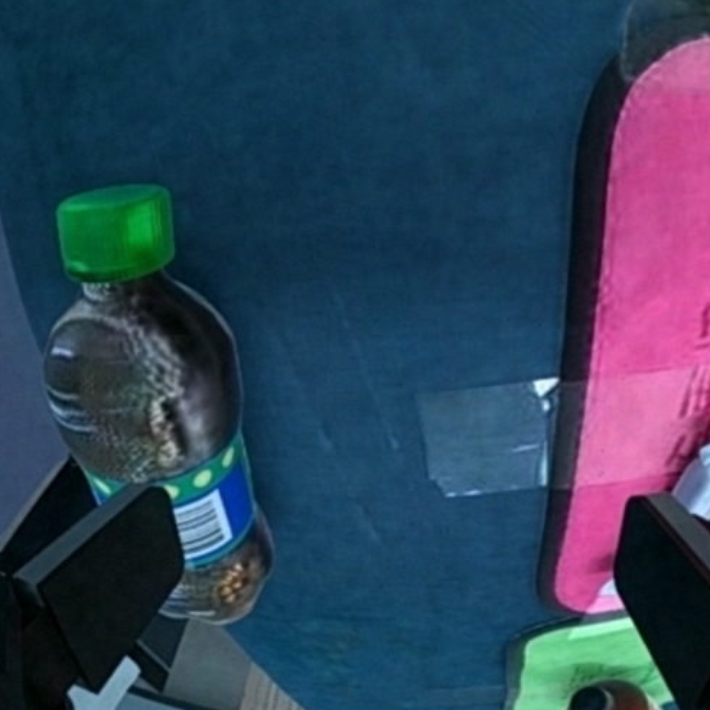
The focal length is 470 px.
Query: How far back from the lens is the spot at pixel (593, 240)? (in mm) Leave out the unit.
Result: 116
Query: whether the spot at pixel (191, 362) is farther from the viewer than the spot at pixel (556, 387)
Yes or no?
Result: no
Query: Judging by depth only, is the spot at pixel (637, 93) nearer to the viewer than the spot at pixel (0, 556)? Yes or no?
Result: yes
